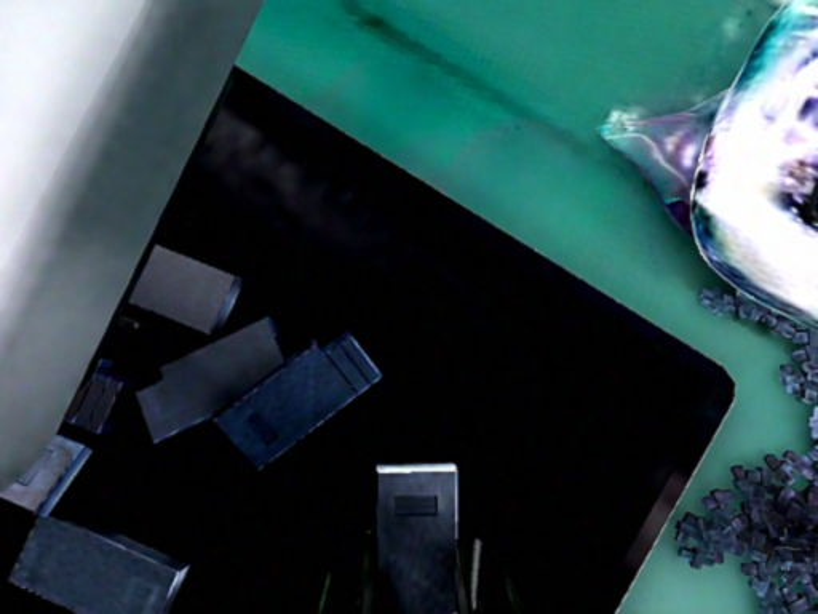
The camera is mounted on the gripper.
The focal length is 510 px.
Looking through the camera, the rectangular housing at (275, 416) is about 14 cm away.
The physical width of the rectangular housing at (275, 416) comes out to 2 cm.
In real life, the rectangular housing at (275, 416) is about 4 cm long.
